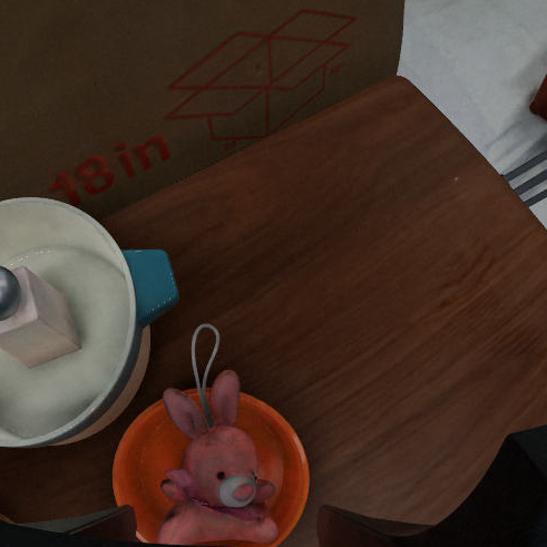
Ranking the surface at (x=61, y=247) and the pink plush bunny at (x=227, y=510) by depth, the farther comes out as the surface at (x=61, y=247).
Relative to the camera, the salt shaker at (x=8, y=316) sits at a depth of 7.4 inches.
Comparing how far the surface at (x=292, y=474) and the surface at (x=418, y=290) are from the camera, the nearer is the surface at (x=292, y=474).
